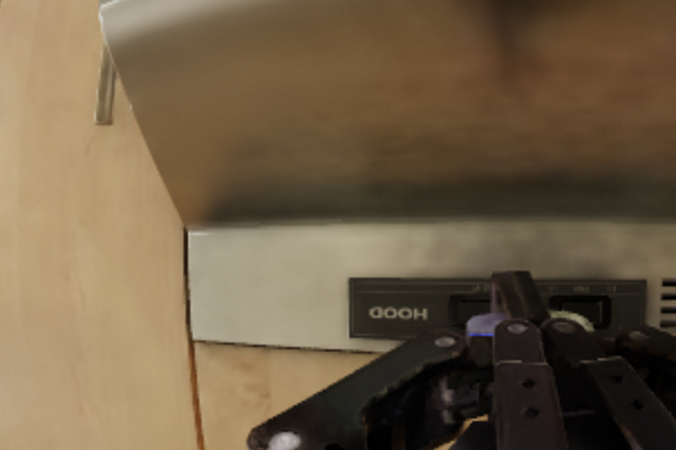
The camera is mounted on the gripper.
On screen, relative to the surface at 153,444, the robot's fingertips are higher.
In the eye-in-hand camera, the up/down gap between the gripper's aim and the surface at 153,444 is 5.5 inches down.
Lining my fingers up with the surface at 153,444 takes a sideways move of 7.9 inches to the left.
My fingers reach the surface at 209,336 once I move 5.8 inches to the left, 2.5 inches down and 3.0 inches forward.
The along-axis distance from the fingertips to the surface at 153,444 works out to 2.5 inches.
